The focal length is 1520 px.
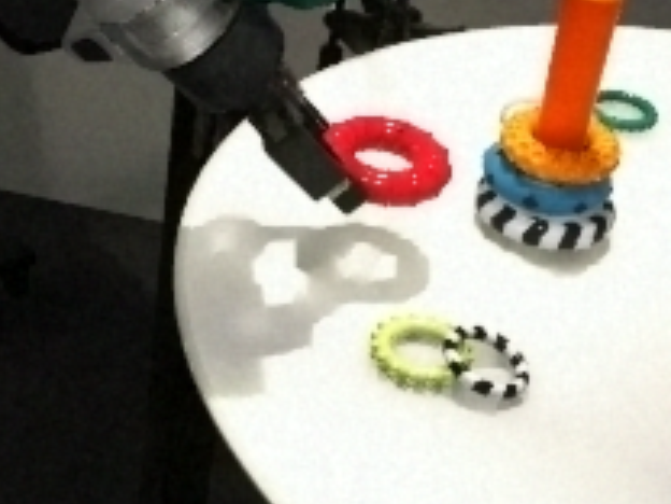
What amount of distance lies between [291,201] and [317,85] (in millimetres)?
190

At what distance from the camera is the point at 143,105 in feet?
9.49

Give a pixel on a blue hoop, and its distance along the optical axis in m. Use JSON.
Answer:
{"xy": [543, 198], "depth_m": 1.094}

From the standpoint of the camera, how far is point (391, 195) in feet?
3.34

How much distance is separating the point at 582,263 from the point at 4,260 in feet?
5.73

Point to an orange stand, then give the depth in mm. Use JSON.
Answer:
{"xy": [566, 79], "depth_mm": 1072}

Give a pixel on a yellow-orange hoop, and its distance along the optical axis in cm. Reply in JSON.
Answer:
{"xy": [517, 150], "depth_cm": 109.6}

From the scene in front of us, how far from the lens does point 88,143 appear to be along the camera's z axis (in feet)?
9.71

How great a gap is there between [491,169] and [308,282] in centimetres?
17.0

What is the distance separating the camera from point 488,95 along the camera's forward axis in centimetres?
131.6

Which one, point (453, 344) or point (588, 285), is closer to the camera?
point (453, 344)

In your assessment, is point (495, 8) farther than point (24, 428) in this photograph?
Yes

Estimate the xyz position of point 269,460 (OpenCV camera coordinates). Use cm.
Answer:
(-3.9, 12.2, 89.6)

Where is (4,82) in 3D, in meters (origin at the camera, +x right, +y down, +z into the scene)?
(-0.641, -0.328, 2.913)

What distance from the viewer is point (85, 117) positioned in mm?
2928

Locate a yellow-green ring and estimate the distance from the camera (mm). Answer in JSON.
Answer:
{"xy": [404, 327], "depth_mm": 1005}

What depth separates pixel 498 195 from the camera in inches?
43.99

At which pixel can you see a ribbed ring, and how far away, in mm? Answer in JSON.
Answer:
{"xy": [427, 147], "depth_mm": 1058}

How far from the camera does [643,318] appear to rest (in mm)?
1068

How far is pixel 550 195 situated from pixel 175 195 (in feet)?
2.14

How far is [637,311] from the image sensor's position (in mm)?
1073
